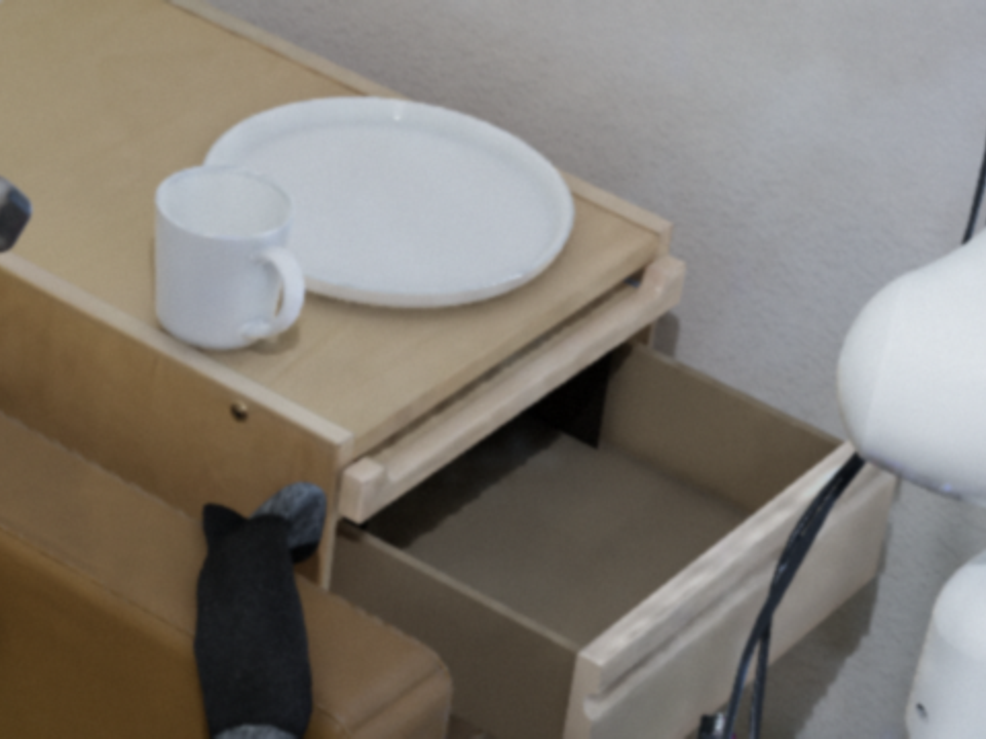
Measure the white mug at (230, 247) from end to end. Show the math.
Actual span ≈ 12.3 cm
Edge pixels: (230, 166), (230, 348)
Span in the image = 348 - 166 = 182 px
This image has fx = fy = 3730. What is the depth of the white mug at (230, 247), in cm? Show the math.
Depth = focal length × actual span / span in the image = 3730 × 12.3 / 182 = 252.1 cm
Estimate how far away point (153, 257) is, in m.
2.57
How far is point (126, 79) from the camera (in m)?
2.77
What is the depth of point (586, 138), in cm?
283.5
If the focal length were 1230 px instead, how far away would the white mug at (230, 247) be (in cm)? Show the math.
Depth = focal length × actual span / span in the image = 1230 × 12.3 / 182 = 83.1 cm
